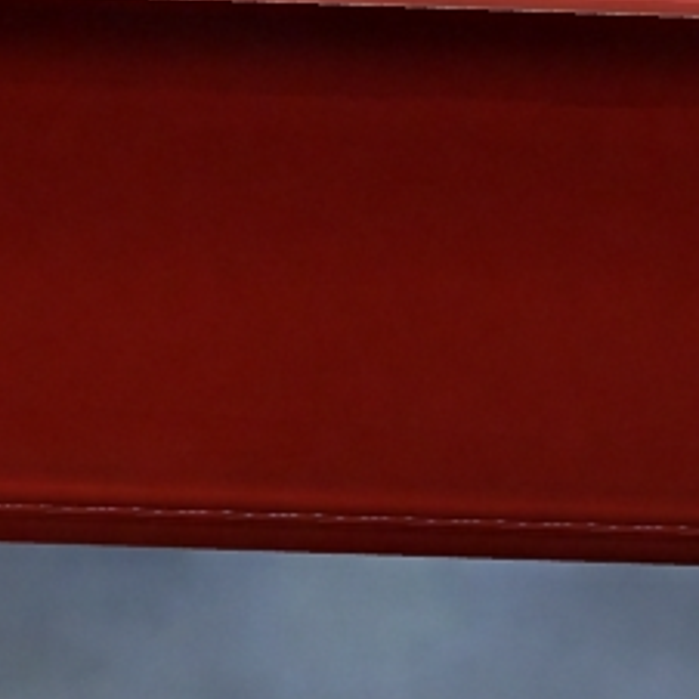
Question: What's the camera depth reading for the surface at (10, 180)? Reply in plain English.
Answer: In this image, the depth of the surface at (10, 180) is roughly 4.5 inches.

Question: How much is the distance from the surface at (363, 378) to the surface at (29, 369)? Reply in plain English.
Answer: In the real scene, the surface at (363, 378) and the surface at (29, 369) are separated by 0.9 inches, point to point.

Question: Estimate, in the real 3D scene, the distance from the surface at (10, 180) to the surface at (688, 434). Reply in plain English.
Answer: Measured point to point, the surface at (10, 180) and the surface at (688, 434) are 1.9 inches apart.

Question: How far does the camera sit from the surface at (363, 378)? Reply in plain English.
Answer: The camera is separated from the surface at (363, 378) by 4.8 inches.

Question: Quick one: the surface at (555, 694) or the surface at (419, 26), which is farther out from the camera? Reply in plain English.
Answer: Depth comparison of the surface at (419, 26) and the surface at (555, 694): the farther is the surface at (555, 694).

Question: Guess how far the surface at (688, 434) is from the lens. Reply in plain English.
Answer: From the viewpoint of this photo, the surface at (688, 434) is 4.9 inches away.

